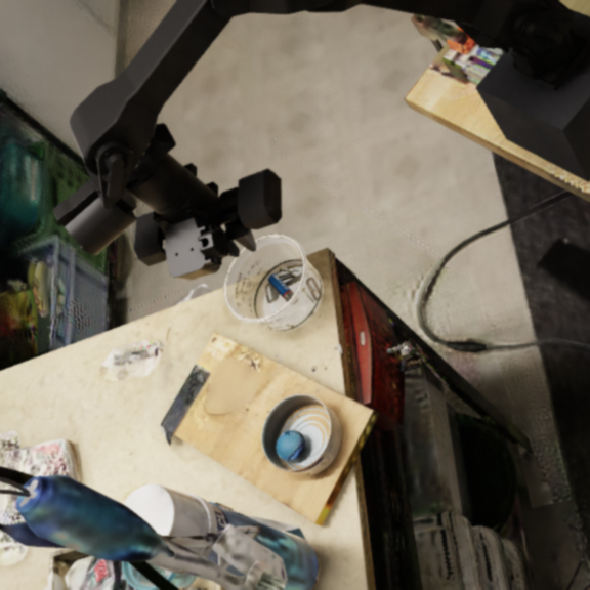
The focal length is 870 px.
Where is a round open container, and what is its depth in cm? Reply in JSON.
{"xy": [318, 462], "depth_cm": 94.2}
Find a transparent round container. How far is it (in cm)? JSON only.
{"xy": [247, 279], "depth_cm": 110.7}
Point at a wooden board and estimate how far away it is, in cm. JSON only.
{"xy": [207, 397], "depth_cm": 108.3}
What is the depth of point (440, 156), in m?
2.233
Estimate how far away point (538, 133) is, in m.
1.076
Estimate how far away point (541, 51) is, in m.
0.966
